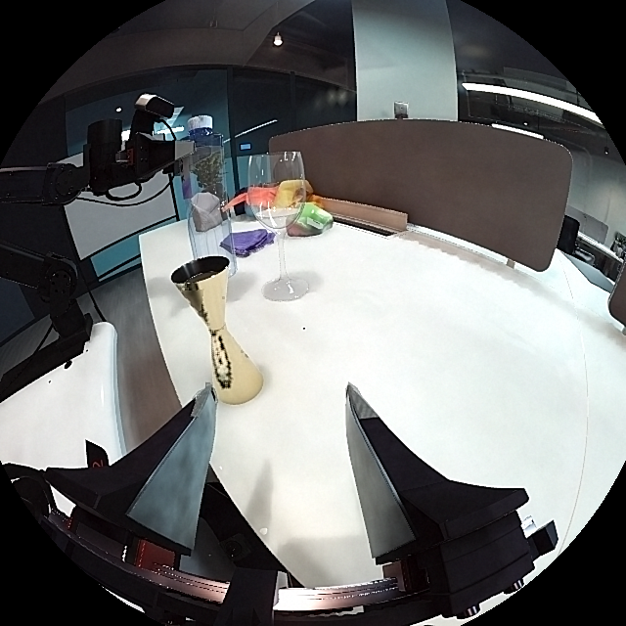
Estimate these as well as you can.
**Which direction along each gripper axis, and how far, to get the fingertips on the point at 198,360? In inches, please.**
Left: 4.2 in, down: 3.0 in, forward: 5.0 in

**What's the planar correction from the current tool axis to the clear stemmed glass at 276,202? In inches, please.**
Left: 0.6 in, up: 3.3 in

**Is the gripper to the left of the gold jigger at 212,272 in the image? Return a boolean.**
False

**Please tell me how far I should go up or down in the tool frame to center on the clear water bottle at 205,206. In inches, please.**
Up: 3.4 in

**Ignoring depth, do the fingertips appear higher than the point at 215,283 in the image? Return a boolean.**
False

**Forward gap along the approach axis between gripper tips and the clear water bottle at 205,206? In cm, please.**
22.2 cm

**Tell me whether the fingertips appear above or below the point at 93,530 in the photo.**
Above

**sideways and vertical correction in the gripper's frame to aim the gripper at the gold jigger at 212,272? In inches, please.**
Left: 2.2 in, up: 1.3 in

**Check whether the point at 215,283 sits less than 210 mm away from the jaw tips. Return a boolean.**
True

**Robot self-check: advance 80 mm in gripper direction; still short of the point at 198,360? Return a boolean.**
True

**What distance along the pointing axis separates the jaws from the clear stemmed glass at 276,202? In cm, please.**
21.4 cm

